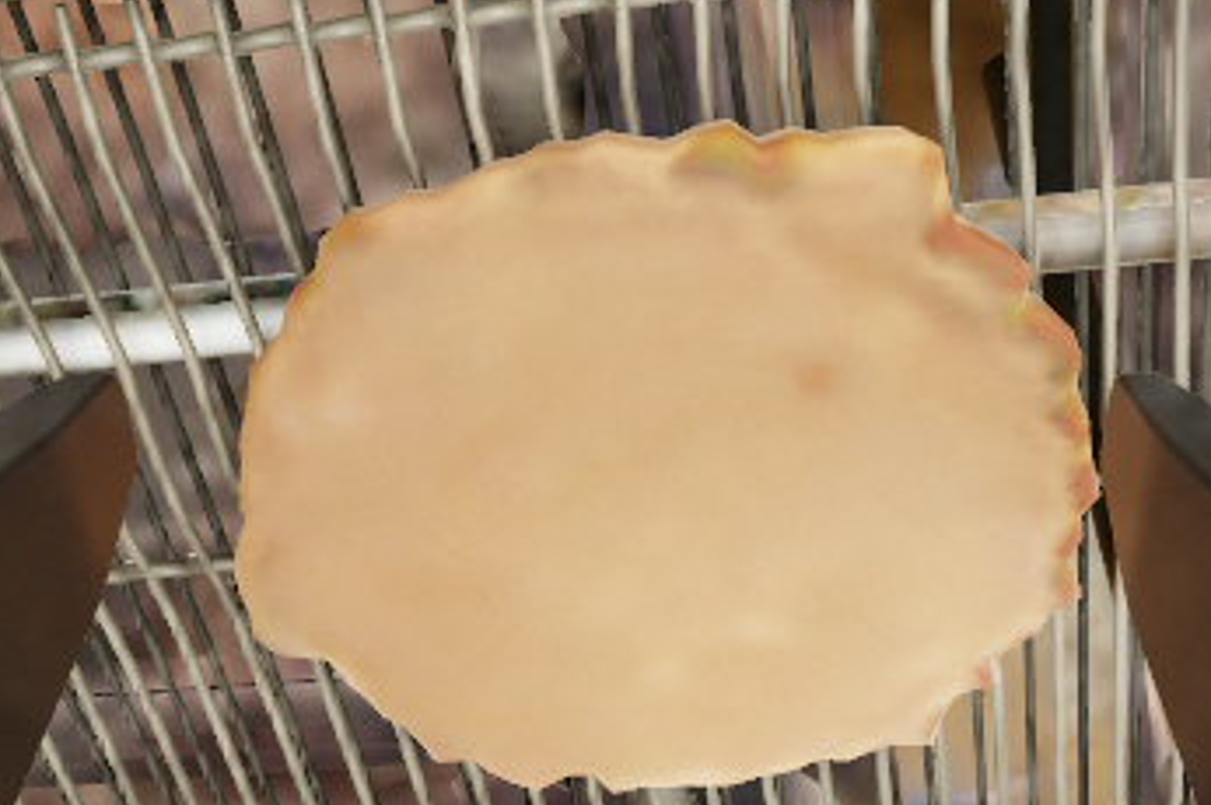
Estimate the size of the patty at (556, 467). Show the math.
True span ~ 8.8 cm
Endpoints: (241, 496), (1088, 419)
Apparent span = sqrt((1088 - 241)**2 + (496 - 419)**2) = 850 px
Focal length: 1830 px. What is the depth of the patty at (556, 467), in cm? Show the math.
Distance from the camera = focal length * true span / apparent span = 1830 * 8.8 / 850 = 18.9 cm
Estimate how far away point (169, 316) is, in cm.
18.8
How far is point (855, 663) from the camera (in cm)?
20.8
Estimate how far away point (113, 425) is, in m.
0.154
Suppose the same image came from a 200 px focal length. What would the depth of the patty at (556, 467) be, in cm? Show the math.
Distance from the camera = focal length * true span / apparent span = 200 * 8.8 / 850 = 2.1 cm
